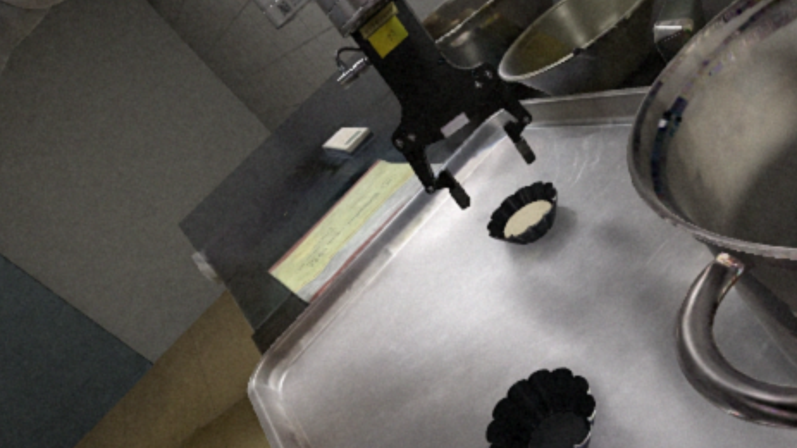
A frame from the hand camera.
Which is nearer to the camera, would you say: the steel bowl at 601,9 or the small white box? Answer in JSON. -> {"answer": "steel bowl"}
Can the hand, opened 4.4 inches, get around the black flower mold at 537,195? Answer in JSON. -> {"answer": true}
